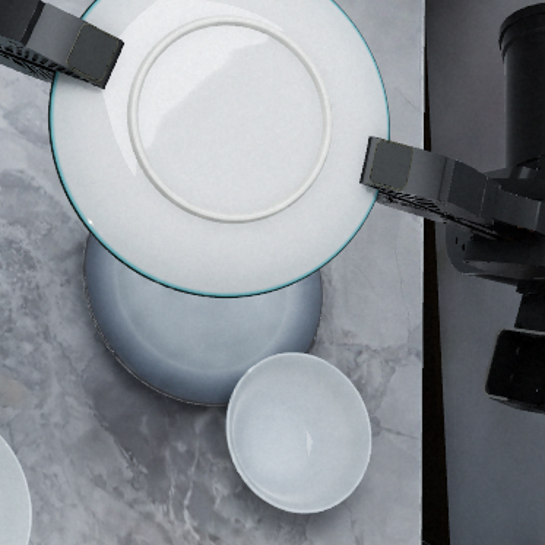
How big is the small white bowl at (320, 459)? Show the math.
Actual size: about 12.0 cm
Opposite edges: (298, 352), (298, 512)
Size in the image = 512 - 352 = 160 px
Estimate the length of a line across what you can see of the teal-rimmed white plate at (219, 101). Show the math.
Actual size: about 16.0 cm
Opposite edges: (112, 72), (375, 200)
Size in the image = sqrt((375 - 112)^2 + (200 - 72)^2) = 292 px
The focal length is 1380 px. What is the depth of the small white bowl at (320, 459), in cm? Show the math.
Distance = focal length * actual size / size in the image = 1380 * 12.0 / 160 = 103.5 cm
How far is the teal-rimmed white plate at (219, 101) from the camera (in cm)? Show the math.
Distance = focal length * actual size / size in the image = 1380 * 16.0 / 292 = 75.6 cm
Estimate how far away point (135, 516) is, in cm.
101.0
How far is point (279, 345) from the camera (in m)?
1.104
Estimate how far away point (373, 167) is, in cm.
76.0
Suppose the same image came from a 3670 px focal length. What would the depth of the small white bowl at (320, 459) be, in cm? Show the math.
Distance = focal length * actual size / size in the image = 3670 * 12.0 / 160 = 275.2 cm
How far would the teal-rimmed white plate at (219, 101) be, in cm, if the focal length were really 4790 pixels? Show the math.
Distance = focal length * actual size / size in the image = 4790 * 16.0 / 292 = 262.5 cm
